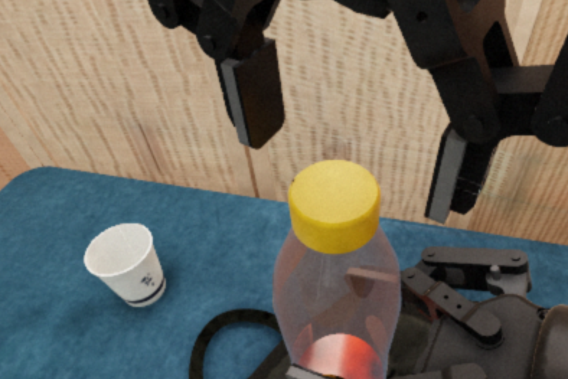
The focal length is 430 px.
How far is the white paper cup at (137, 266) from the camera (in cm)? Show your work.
Real span ≈ 10.2 cm
Endpoints: (99, 234), (164, 288)
Apparent span = √((164 - 99)² + (288 - 234)²) = 85 px
Distance from the camera = focal length × real span / apparent span = 430 × 10.2 / 85 = 51.6 cm
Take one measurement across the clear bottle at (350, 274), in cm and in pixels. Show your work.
Real span ≈ 5.9 cm
Endpoints: (272, 274), (400, 274)
Apparent span = 400 - 272 = 128 px
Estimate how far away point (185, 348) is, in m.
0.502
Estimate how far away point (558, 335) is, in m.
0.167
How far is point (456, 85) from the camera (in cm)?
10.3
